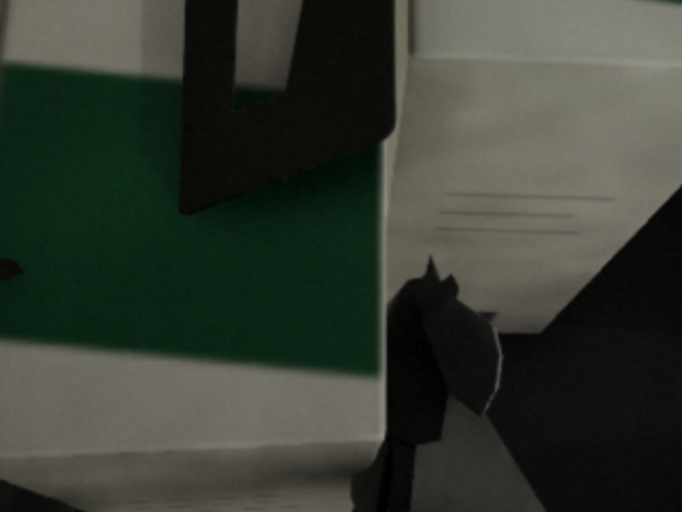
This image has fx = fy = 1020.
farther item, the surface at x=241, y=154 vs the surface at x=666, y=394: surface at x=666, y=394
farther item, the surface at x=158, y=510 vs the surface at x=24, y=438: surface at x=158, y=510
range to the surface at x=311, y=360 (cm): 10
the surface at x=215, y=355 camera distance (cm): 10
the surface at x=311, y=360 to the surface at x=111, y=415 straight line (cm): 2
